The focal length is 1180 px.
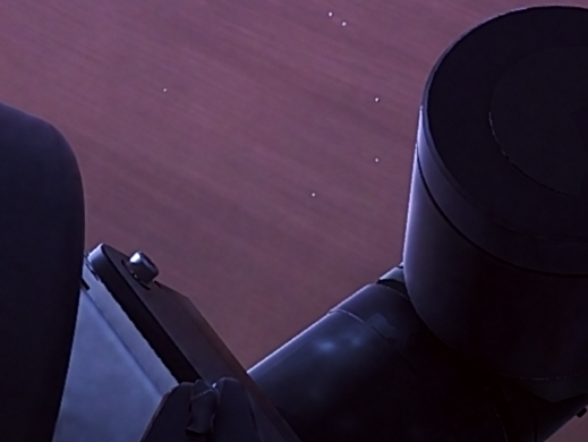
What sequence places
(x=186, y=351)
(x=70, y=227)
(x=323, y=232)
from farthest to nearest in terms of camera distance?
(x=323, y=232), (x=186, y=351), (x=70, y=227)

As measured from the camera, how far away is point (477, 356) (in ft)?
0.877

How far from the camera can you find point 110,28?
0.536 m

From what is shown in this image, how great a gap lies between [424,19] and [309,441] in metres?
0.313

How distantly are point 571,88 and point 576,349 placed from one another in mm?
58

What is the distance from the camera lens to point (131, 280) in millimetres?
206

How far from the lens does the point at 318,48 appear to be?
1.733 ft

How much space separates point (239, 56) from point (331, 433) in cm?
29.1

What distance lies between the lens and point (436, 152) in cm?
23.0

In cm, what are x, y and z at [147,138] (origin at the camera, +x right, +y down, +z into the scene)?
(-6.3, -3.5, 50.3)

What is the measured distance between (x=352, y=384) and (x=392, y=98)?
26.2 centimetres

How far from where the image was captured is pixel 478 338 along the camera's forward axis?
0.260 m

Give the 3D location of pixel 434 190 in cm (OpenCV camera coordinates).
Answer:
(2.8, -0.6, 23.7)

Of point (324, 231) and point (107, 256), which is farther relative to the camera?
point (324, 231)

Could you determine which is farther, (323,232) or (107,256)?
(323,232)

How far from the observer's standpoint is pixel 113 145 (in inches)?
19.74

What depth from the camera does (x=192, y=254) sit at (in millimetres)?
472

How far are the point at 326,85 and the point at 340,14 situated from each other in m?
0.043

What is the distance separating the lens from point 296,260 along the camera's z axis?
18.50 inches

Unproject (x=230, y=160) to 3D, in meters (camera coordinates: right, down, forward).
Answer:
(-0.027, -0.026, 0.496)

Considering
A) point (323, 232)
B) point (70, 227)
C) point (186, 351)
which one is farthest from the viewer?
point (323, 232)

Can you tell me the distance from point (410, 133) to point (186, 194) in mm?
99

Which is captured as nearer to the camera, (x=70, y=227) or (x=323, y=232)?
(x=70, y=227)
